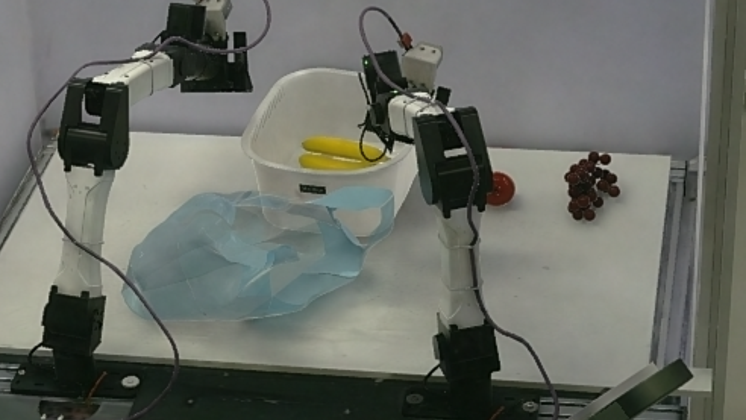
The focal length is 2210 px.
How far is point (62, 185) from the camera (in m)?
3.923
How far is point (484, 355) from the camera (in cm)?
322.4
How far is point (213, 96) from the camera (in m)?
4.002
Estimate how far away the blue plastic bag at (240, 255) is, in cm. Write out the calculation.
True span ≈ 38.2 cm
Edge pixels: (128, 260), (369, 250)
Span in the image = √((369 - 128)² + (260 - 250)²) = 241 px
Distance from the camera = focal length · true span / span in the image = 2210 · 38.2 / 241 = 350.3 cm
